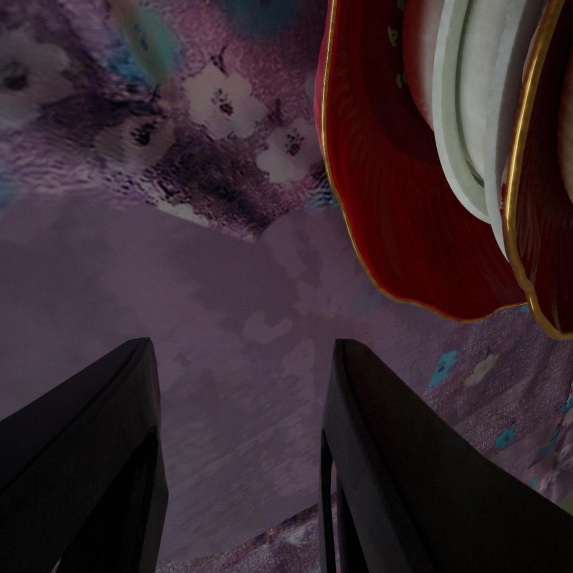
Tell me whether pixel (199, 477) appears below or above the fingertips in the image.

Below.

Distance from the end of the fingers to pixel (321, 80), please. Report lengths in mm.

Around 88 millimetres.

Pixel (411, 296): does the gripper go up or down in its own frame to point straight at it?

Down.

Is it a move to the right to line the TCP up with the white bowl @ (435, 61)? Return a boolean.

True

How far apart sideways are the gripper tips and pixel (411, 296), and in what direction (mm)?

Right by 50 millimetres.

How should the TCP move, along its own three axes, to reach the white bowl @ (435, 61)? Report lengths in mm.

Right by 47 millimetres, up by 25 millimetres, forward by 97 millimetres.

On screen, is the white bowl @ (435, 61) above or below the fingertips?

Above.

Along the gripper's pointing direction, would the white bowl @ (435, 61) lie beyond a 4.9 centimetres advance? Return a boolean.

True

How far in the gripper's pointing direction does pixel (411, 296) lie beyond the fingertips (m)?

Around 0.101 metres.

